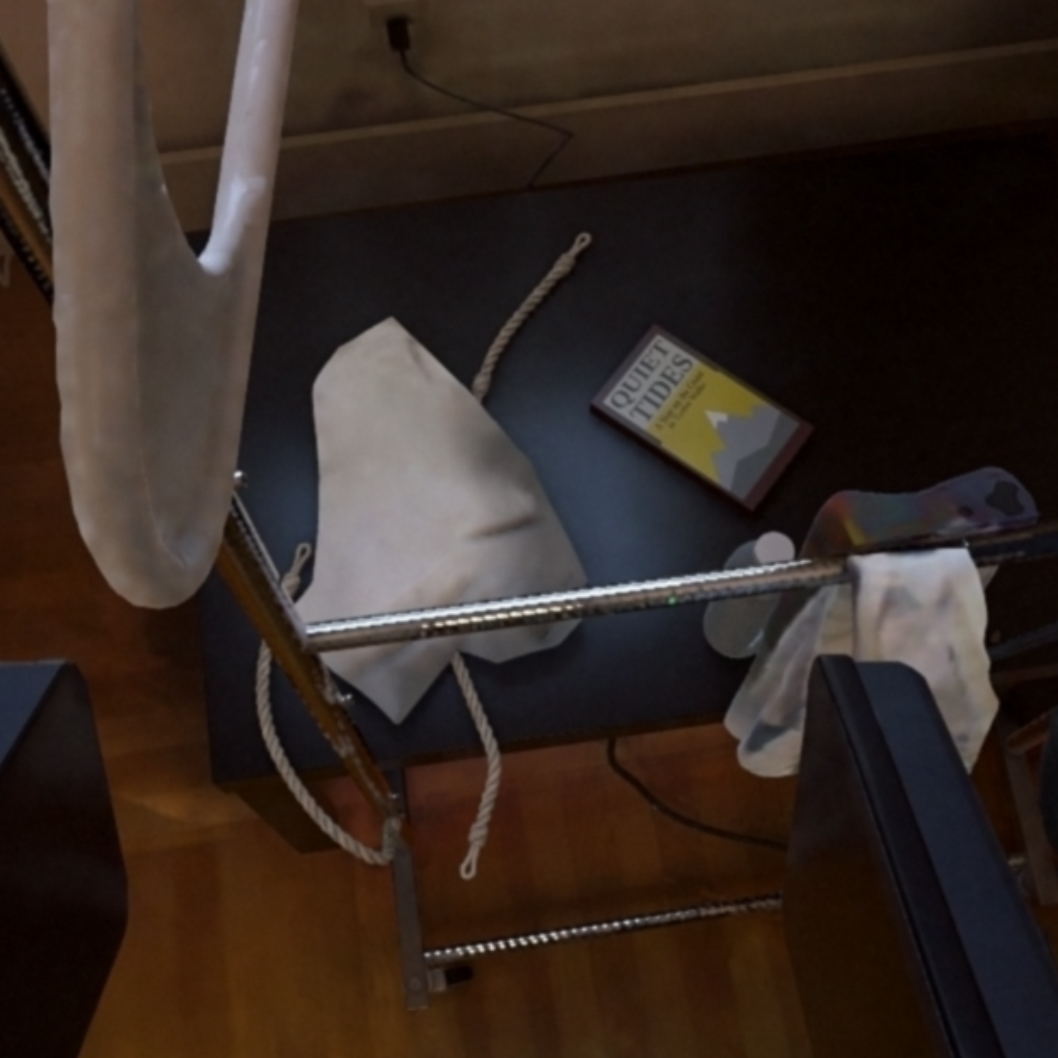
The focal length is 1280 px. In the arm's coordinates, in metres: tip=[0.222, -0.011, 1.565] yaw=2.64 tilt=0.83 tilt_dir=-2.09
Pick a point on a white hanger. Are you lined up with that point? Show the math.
White hanger: at (120, 273)
Where the gripper would land if it went straight down: (525, 1016)
Offset right in the picture: about -0.032 m
Offset up in the picture: about 0.048 m
Picture right, in the arm's axes = (cos(yaw), sin(yaw)) = (cos(2.64), sin(2.64)) = (-0.877, 0.481)
Picture up, in the arm's axes = (-sin(yaw), cos(yaw)) = (-0.481, -0.877)
Move = offset right * picture right + offset up * picture up = -0.032 * (-0.877, 0.481) + 0.048 * (-0.481, -0.877) = (0.005, -0.057) m
Target = tip + move = (0.222, -0.011) + (0.005, -0.057) = (0.227, -0.068) m
Length of the move = sqrt(0.005^2 + (-0.057)^2) = 0.057 m
Lined up (within 0.02 m)? 0.057 >= 0.02, so no
